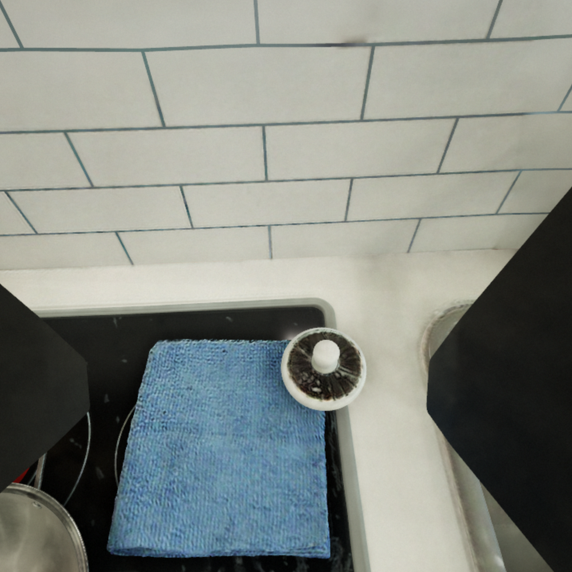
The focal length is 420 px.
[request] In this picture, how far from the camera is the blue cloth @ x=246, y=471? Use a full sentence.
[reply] The distance from the camera to the blue cloth @ x=246, y=471 is 21.1 cm.
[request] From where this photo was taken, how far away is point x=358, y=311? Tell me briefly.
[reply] The distance between the lens and point x=358, y=311 is 27.7 cm.
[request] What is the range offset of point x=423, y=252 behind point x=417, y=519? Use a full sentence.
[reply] The offset in depth of point x=423, y=252 relative to point x=417, y=519 is 9.7 cm.
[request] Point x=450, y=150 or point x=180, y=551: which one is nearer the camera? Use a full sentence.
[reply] Between point x=180, y=551 and point x=450, y=150, the nearer to the camera turns out to be point x=180, y=551.
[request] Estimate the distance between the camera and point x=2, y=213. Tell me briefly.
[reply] Judging by eye, point x=2, y=213 is 25.1 cm from the camera.
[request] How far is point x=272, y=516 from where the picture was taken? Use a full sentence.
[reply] The distance from the camera to point x=272, y=516 comes out to 19.9 cm.
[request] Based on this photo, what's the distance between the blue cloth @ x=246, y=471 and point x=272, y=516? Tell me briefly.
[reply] The blue cloth @ x=246, y=471 and point x=272, y=516 are 2.4 cm apart.
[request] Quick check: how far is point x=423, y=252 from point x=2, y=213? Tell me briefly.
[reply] distance from point x=423, y=252 to point x=2, y=213 is roughly 27.6 cm
